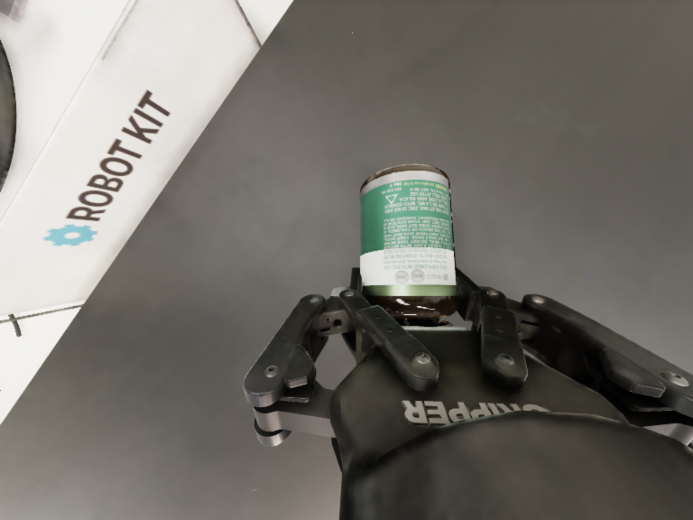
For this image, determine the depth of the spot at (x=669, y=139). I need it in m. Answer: 0.196 meters
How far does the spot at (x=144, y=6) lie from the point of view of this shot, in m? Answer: 0.168 meters
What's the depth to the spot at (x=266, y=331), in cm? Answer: 25.8 centimeters
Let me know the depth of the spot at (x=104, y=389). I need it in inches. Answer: 11.5 inches
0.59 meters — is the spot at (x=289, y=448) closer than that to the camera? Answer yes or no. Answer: Yes
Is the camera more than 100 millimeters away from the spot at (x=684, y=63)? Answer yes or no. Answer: Yes
